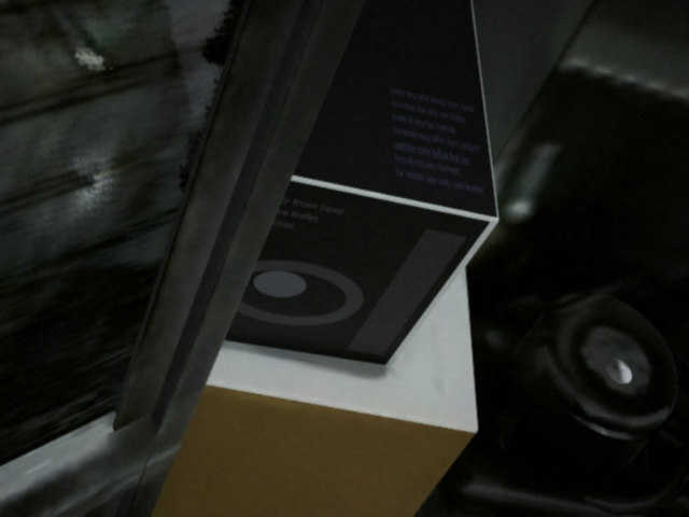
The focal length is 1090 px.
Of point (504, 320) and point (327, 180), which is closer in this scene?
point (327, 180)

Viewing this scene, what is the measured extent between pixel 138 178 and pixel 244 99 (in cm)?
3.1

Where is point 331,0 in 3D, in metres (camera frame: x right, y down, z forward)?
(-0.003, -0.052, 0.219)

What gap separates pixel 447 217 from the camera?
0.347 m

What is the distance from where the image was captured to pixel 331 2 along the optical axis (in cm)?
22.0

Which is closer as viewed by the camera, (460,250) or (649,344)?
(460,250)

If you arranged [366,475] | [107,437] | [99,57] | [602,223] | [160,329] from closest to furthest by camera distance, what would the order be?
[99,57]
[160,329]
[107,437]
[366,475]
[602,223]

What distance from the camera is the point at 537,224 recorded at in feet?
1.557

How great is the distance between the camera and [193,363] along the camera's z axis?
1.024ft

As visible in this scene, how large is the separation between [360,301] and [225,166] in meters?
0.124

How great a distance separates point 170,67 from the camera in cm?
23.2

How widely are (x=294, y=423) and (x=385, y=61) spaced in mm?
139

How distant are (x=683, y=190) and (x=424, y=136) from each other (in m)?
0.153

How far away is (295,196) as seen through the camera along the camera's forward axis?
0.337 metres

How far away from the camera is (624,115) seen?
429 millimetres

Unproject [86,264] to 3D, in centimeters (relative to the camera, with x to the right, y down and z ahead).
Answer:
(-6.4, 0.1, 26.9)

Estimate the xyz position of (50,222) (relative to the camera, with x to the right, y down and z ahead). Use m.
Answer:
(-0.066, -0.008, 0.245)

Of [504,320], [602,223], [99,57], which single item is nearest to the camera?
[99,57]

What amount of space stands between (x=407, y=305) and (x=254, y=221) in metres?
0.129

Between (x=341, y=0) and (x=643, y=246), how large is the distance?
29.7cm

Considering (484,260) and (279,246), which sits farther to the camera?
(484,260)

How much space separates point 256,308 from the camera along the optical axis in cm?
38.9

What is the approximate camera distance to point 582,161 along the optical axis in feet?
1.467
